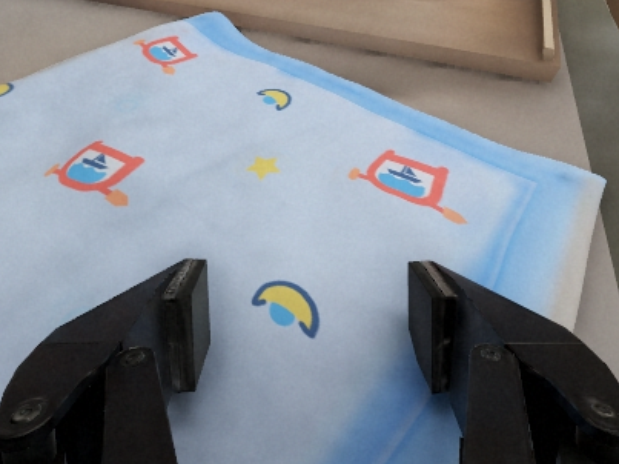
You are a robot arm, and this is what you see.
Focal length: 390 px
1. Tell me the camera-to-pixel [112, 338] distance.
Roughly 71 mm.
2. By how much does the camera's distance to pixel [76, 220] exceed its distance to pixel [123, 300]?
Something like 60 mm.
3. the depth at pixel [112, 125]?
I'd say 180 mm.
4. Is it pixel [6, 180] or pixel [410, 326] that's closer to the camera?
I'd say pixel [410, 326].
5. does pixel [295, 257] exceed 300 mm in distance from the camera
Nope
